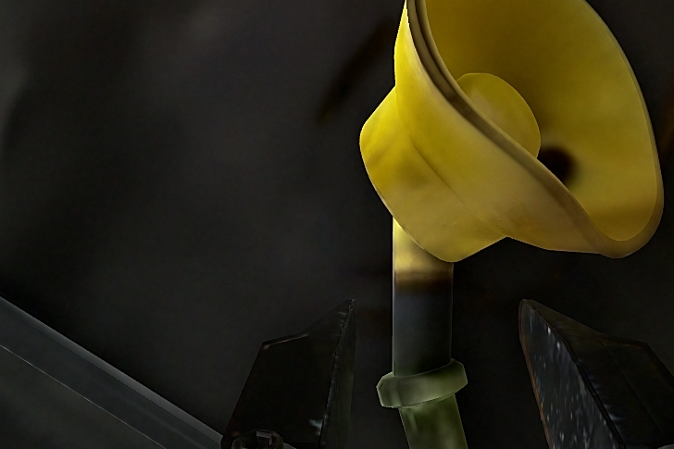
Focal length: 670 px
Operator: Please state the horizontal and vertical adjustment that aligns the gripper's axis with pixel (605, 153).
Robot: 3.4 cm right and 2.9 cm up, then it's aligned.
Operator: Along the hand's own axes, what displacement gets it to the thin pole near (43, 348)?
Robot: Head 8.6 cm left, 1.3 cm down and 0.7 cm forward.
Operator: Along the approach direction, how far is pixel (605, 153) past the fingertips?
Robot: Looks like 1.5 cm.
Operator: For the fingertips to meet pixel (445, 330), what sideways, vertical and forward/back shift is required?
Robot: Shift 0.2 cm right, 0.7 cm down and 0.6 cm forward.
